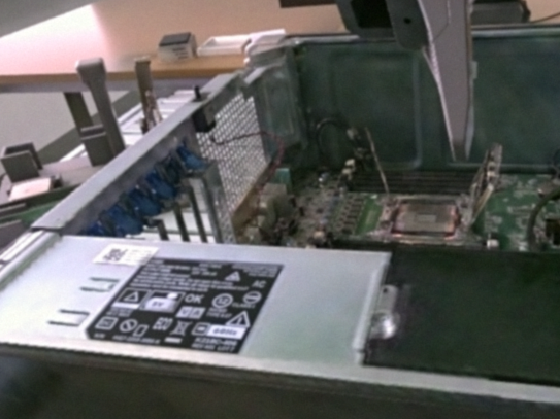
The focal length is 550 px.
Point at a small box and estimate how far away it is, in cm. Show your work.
Pixel: (175, 45)
Edge pixels: (156, 49), (196, 43)
Size in the image = sqrt((196 - 156)**2 + (49 - 43)**2) = 40 px
True size ~ 10.8 cm
Depth = focal length * true size / size in the image = 550 * 10.8 / 40 = 148.5 cm
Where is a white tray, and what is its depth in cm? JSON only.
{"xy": [217, 47], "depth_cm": 140.9}
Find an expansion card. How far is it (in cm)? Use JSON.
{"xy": [145, 68], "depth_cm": 69.4}
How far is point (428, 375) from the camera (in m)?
0.17
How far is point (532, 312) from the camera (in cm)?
19.1
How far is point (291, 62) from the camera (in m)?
0.54
